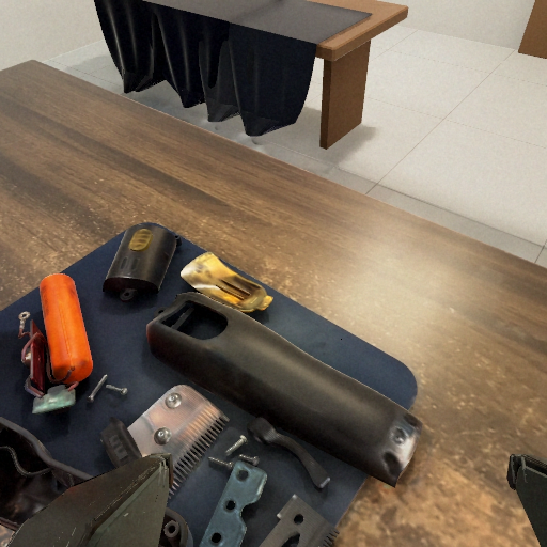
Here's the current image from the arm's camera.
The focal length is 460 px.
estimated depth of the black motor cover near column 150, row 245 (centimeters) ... 28.2
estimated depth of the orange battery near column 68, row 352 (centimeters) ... 22.6
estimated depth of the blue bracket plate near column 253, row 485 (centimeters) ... 19.2
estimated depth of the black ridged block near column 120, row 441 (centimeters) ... 20.3
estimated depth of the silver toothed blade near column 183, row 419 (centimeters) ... 21.8
